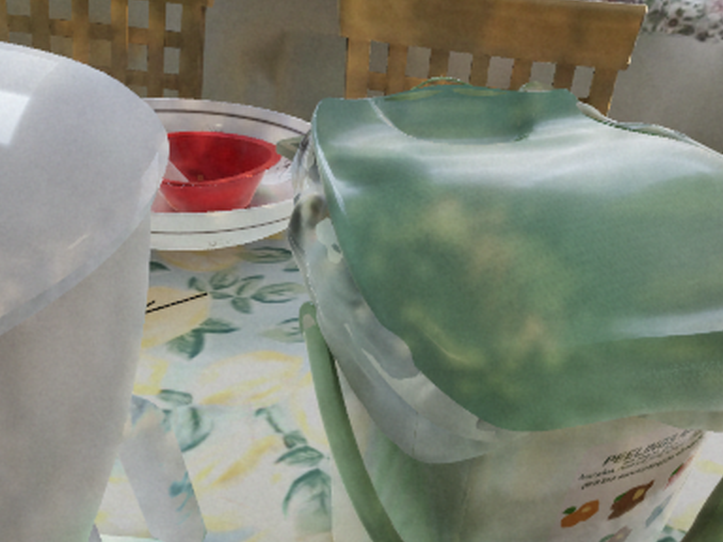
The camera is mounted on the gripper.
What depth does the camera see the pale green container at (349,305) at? 10.4 inches.
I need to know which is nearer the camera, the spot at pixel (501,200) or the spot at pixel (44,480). The spot at pixel (44,480).
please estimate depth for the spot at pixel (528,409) 9.3 inches.
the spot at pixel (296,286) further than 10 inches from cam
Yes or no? Yes.
